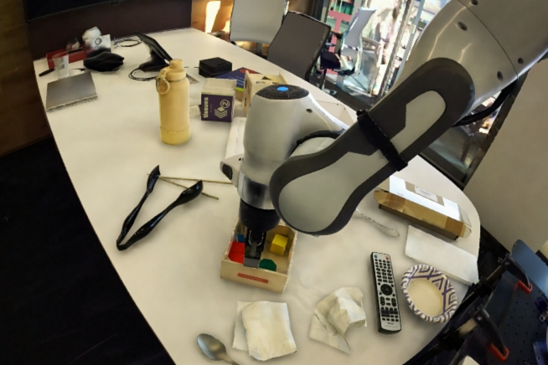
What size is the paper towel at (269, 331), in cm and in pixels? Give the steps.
True size ≈ 10.2 cm
Endpoints: (234, 331), (290, 331)
Apparent size = 290 − 234 = 56 px
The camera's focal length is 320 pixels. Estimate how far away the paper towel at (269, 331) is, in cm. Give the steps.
Depth = focal length × true size / apparent size = 320 × 10.2 / 56 = 58.3 cm
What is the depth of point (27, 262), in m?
1.413
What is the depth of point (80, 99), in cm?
109.0
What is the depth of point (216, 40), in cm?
182.6
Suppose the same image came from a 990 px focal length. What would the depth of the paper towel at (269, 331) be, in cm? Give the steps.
Depth = focal length × true size / apparent size = 990 × 10.2 / 56 = 180.3 cm
